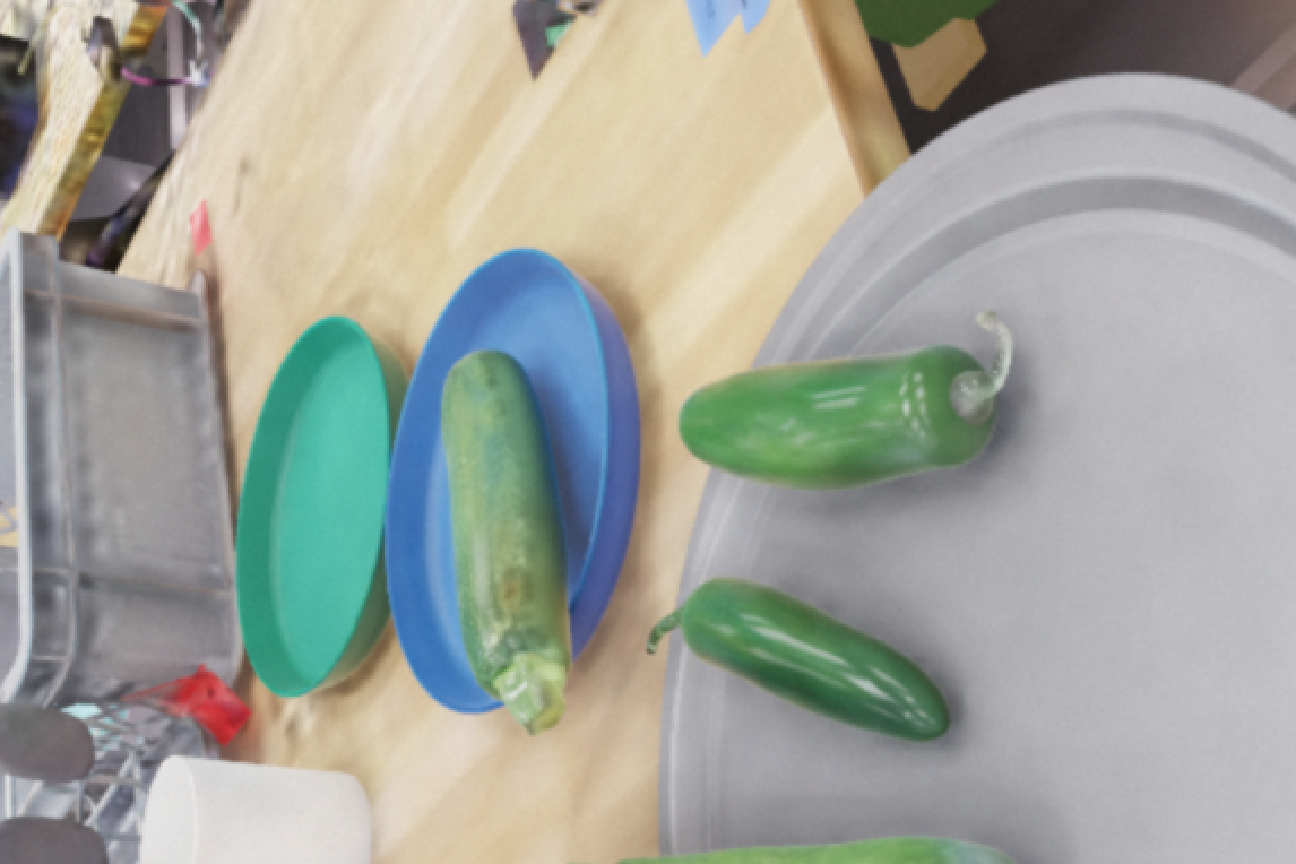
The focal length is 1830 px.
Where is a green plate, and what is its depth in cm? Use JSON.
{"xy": [333, 482], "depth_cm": 90.5}
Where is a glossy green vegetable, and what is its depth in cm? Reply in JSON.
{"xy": [874, 700], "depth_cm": 50.7}
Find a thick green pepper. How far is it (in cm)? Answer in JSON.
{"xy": [914, 403], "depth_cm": 48.8}
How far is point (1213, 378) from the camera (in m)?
0.45
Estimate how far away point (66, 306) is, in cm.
104.2
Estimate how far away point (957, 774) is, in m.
0.51
